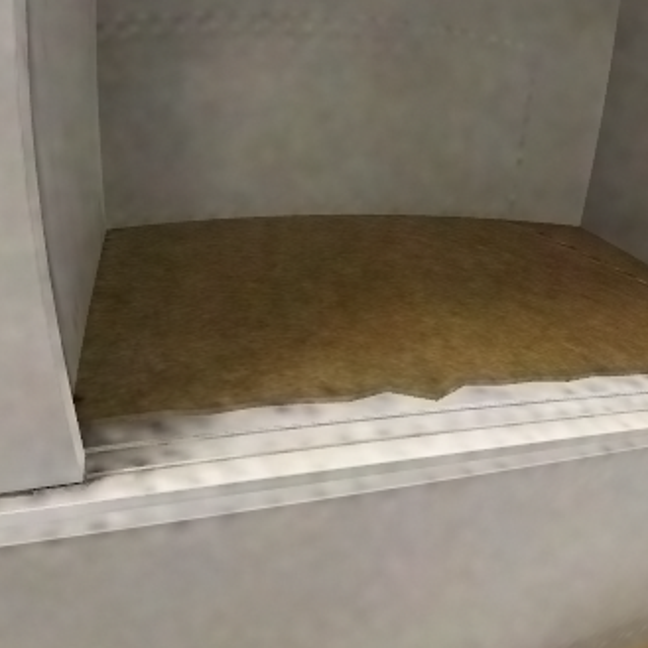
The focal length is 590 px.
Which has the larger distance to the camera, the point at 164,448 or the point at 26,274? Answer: The point at 164,448.
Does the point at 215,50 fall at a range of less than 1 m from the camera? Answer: Yep.
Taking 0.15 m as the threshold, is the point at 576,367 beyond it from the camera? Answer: Yep.
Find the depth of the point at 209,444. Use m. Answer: 0.220 m.
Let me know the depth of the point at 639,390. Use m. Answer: 0.281 m.
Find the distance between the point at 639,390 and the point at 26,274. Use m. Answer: 0.283 m.
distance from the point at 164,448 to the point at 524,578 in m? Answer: 0.188 m.
